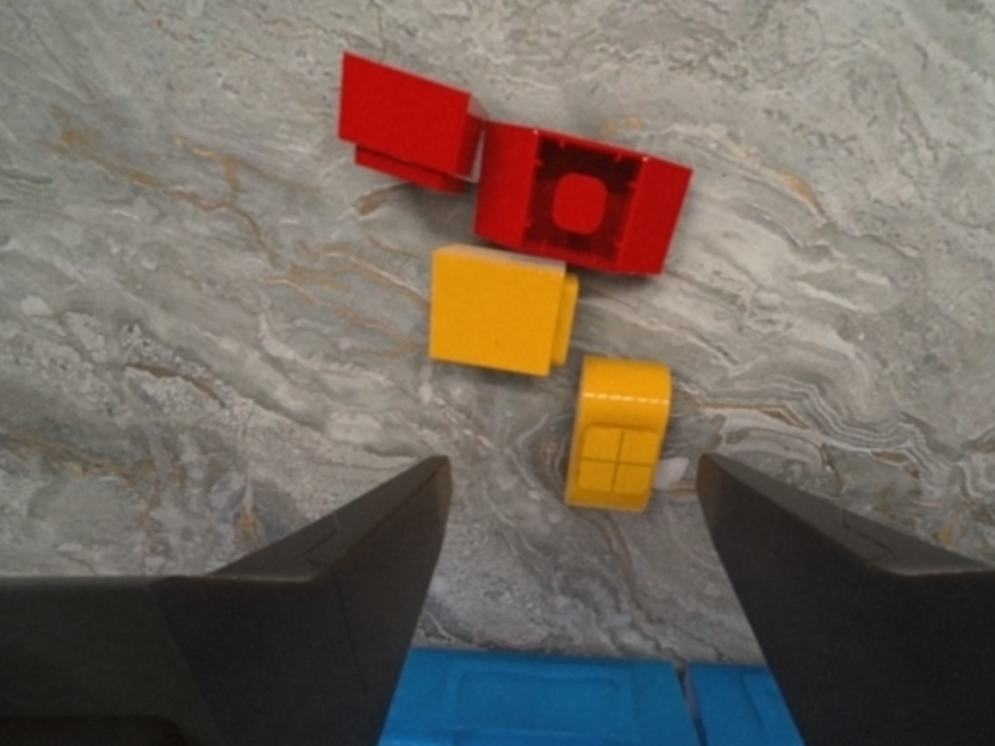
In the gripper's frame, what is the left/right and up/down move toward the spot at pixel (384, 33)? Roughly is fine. left: 5 cm, then up: 11 cm
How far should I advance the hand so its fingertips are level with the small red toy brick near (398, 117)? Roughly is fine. about 4 cm
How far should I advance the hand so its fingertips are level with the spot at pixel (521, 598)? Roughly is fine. about 8 cm
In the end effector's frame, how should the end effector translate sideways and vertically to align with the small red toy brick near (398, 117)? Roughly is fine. left: 4 cm, then up: 8 cm
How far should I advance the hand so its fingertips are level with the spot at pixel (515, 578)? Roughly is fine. about 8 cm
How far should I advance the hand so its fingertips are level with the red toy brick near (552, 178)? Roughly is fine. about 6 cm
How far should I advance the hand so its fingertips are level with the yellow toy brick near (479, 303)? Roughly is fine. about 4 cm
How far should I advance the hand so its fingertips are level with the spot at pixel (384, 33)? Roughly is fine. about 7 cm
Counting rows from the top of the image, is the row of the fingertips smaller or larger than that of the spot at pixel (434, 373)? larger
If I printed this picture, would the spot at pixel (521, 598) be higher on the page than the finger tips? no
